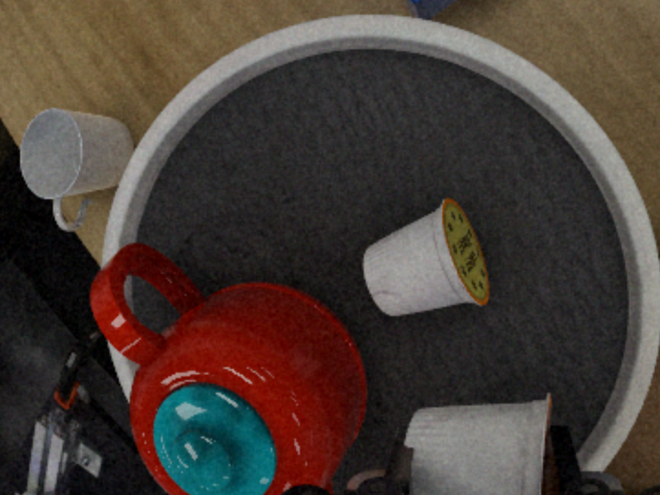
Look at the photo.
pixel column 459, row 393 to the red toy teapot seen at column 216, row 333 depth separation: 5.4 cm
depth difference (the white mug seen at column 59, row 170 farther than pixel column 361, row 400): 21.0 cm
pixel column 161, row 178 depth from viewpoint: 30.5 cm
pixel column 251, row 280 depth estimate: 30.4 cm
the white mug seen at column 59, row 170 / the red toy teapot seen at column 216, row 333 distance: 34.4 cm
sensor-to-pixel column 222, row 8 distance: 46.9 cm
camera depth of pixel column 607, row 349: 26.0 cm
